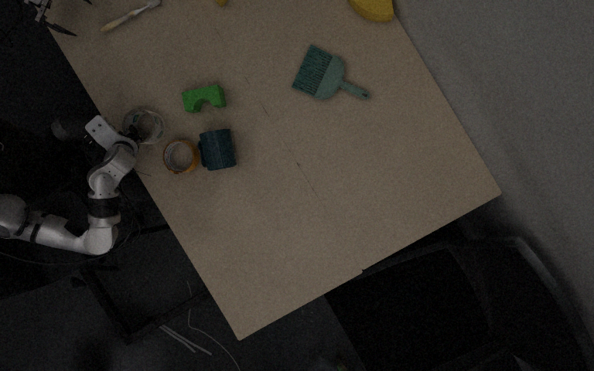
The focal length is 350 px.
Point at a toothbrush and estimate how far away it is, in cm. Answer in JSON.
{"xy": [108, 26], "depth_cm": 95.8}
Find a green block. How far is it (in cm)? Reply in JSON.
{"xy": [194, 104], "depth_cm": 91.3}
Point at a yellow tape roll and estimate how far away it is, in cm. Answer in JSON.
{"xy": [166, 150], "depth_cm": 94.3}
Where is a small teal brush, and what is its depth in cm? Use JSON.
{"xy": [332, 77], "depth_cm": 90.3}
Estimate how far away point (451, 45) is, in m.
0.705
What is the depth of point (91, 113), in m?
1.173
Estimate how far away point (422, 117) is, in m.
0.894
